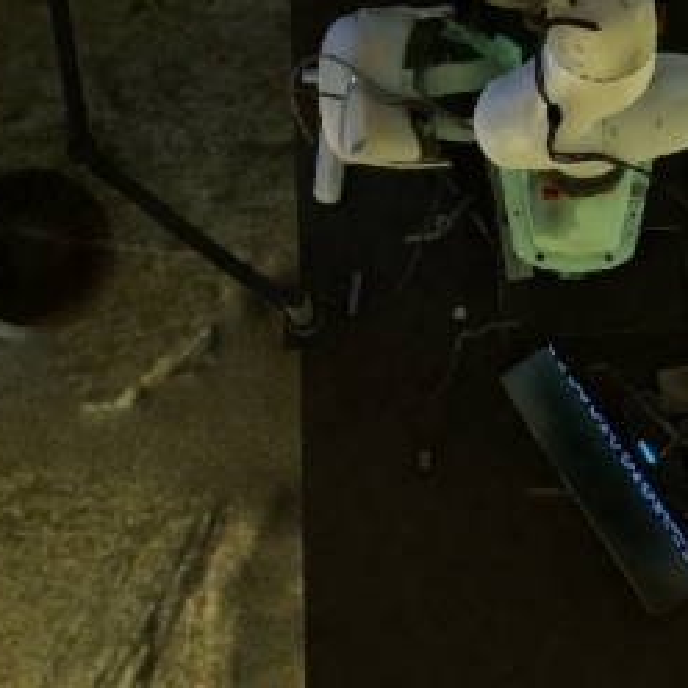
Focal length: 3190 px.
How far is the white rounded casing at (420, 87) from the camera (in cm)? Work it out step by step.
True size ≈ 18.0 cm
Edges: (420, 9), (420, 169)
Apparent size = 169 - 9 = 160 px
Distance = focal length × true size / apparent size = 3190 × 18.0 / 160 = 358.9 cm
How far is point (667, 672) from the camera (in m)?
3.715
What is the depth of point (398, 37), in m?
3.533
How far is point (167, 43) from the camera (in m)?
4.447
